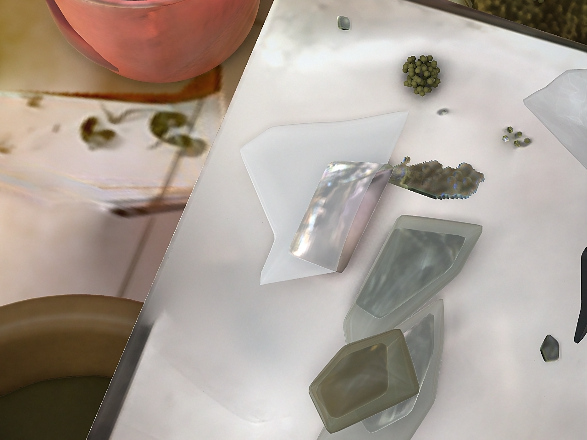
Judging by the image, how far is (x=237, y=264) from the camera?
1673 mm

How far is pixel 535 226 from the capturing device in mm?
1675

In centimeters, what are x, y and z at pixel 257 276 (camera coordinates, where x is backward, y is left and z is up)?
(-167.0, 2.6, -4.2)

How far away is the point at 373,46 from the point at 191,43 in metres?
0.394

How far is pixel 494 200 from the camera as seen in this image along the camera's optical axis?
1683 mm

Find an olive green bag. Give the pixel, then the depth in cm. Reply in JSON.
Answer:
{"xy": [368, 382], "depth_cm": 157.1}

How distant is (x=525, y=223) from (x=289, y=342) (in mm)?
198

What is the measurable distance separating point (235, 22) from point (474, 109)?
0.457 meters

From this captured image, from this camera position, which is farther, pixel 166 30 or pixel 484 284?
pixel 166 30

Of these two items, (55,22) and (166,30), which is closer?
(166,30)

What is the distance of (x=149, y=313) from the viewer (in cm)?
166.3

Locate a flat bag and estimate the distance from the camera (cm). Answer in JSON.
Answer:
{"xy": [323, 184], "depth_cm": 166.0}

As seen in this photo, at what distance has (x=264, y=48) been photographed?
173.1 centimetres

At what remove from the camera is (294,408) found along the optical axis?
163.5 cm

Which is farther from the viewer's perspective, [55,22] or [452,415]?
[55,22]

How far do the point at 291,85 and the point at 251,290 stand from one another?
0.167 meters

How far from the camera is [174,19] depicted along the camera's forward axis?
200.4 centimetres

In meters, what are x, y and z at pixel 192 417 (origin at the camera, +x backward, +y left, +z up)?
(-1.636, 0.074, -0.144)

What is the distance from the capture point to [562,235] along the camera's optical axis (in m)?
1.672
